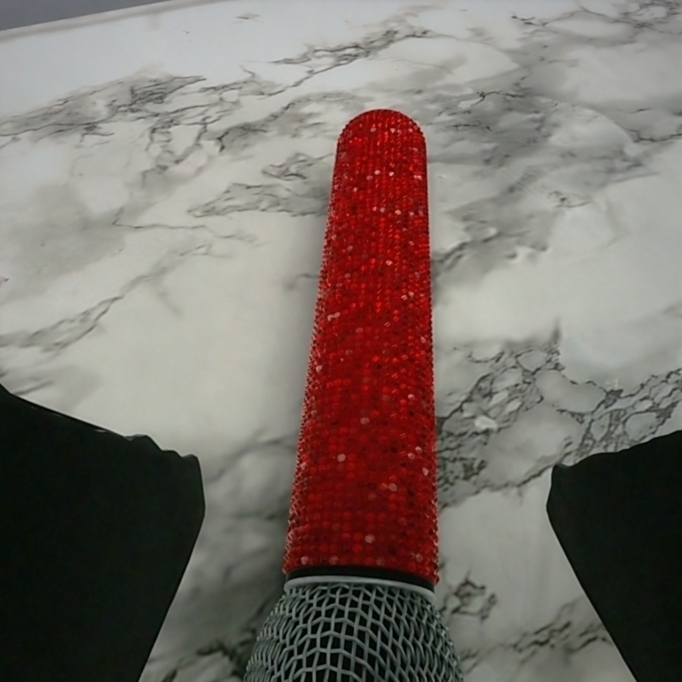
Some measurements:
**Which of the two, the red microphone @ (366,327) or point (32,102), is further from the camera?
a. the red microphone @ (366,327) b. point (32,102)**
b. point (32,102)

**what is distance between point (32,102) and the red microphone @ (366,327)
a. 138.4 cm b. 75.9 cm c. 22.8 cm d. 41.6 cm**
c. 22.8 cm

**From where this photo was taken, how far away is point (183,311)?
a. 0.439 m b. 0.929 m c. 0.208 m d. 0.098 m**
c. 0.208 m

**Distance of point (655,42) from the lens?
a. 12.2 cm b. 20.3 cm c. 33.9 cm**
c. 33.9 cm

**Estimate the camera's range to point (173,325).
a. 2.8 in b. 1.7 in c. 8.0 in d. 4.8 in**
c. 8.0 in

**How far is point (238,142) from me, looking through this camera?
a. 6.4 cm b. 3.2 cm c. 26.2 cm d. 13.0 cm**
c. 26.2 cm

